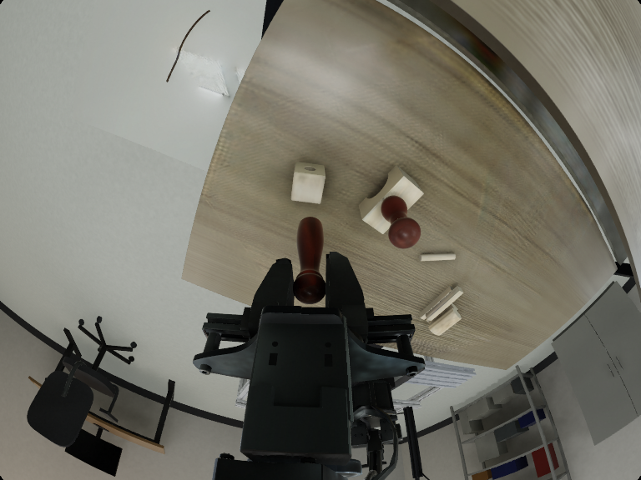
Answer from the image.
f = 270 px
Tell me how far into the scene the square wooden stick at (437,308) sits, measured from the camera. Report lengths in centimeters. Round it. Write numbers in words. thirty-seven centimetres
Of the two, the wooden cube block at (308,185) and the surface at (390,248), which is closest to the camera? the wooden cube block at (308,185)
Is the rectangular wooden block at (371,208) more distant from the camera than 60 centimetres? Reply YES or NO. NO
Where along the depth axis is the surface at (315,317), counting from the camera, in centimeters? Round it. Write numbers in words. eight centimetres
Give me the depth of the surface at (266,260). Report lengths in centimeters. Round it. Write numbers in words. thirty-four centimetres
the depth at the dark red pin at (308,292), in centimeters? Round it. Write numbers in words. fourteen centimetres
